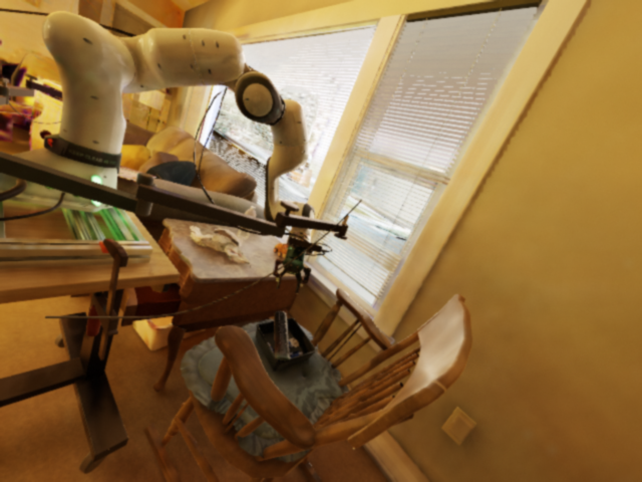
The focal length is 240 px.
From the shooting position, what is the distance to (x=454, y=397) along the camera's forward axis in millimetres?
939

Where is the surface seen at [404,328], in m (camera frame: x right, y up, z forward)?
(0.381, -0.399, 1.091)

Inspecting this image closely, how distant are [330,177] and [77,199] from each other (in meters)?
1.108

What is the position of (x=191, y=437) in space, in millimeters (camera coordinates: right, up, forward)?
(-406, -612, 749)

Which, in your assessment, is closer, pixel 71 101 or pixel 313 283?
pixel 71 101

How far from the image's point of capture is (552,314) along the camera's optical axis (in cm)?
77.5

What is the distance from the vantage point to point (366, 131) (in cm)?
130.0

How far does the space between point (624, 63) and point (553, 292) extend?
712 millimetres

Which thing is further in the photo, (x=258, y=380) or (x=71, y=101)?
(x=71, y=101)

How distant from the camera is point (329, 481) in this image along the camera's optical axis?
97.6 cm

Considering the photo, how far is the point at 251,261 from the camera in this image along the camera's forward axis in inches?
45.35

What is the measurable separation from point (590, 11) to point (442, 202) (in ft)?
2.339

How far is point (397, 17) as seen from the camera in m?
1.212

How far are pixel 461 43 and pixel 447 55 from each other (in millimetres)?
63

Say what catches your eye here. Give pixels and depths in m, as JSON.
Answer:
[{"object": "rocking chair", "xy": [361, 408], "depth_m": 0.533}, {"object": "window blind", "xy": [454, 31], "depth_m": 1.038}, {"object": "dark open container", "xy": [295, 331], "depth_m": 0.932}]

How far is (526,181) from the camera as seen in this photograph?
844 mm

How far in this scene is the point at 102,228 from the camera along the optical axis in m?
0.626
